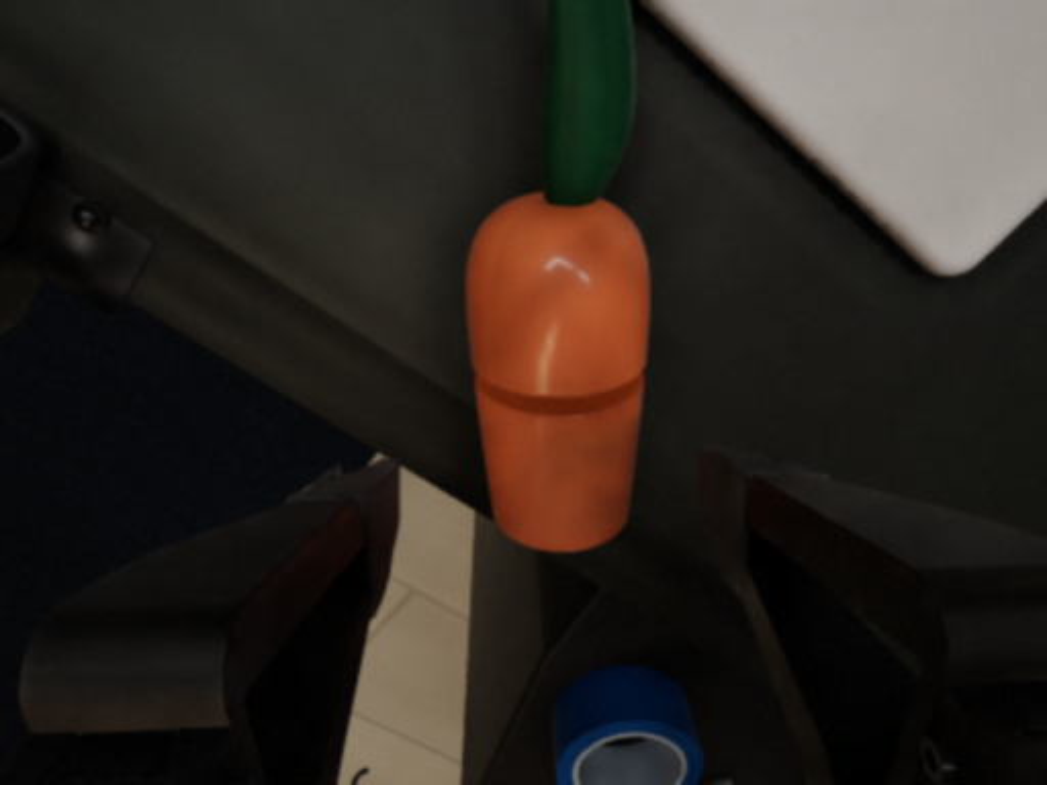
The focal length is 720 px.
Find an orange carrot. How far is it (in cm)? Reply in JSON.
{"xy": [532, 354], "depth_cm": 14.2}
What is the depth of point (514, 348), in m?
0.143
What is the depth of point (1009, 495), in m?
0.208
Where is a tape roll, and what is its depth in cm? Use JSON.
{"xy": [667, 716], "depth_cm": 48.3}
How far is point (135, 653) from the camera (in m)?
0.068
